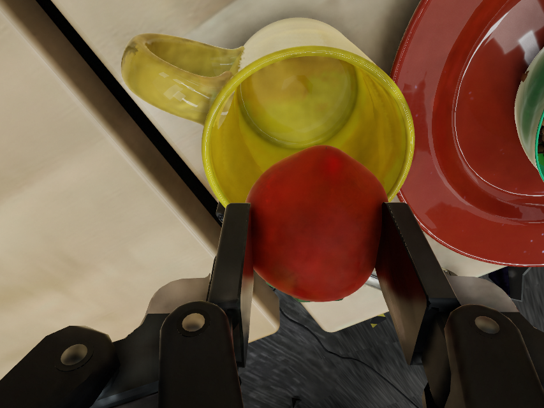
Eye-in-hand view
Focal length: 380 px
**distance from camera to the surface at (375,211)? No need to be exact. Reply in plain English.**
The surface at (375,211) is at a depth of 10 cm.

**Judging from the image, how far is the surface at (6,165) from the surface at (272,278)? No need to be exact. Reply in plain English.**
The straight-line distance between the surface at (6,165) and the surface at (272,278) is 25 cm.

**What's the depth of the surface at (6,165) in this frame? No need to be exact. Reply in plain English.**
The z-distance from the camera to the surface at (6,165) is 27 cm.

**Given 20 cm, is the surface at (272,278) nearer the camera than that? Reply YES or NO.**
YES

**Quick one: depth of the surface at (204,312)? No need to be exact. Reply in plain English.**
The range from the camera to the surface at (204,312) is 7 cm.

**Where along the depth axis is the surface at (225,41), counting from the camera? No need to be exact. Reply in plain English.**
Along the camera's viewing axis, the surface at (225,41) is 22 cm out.

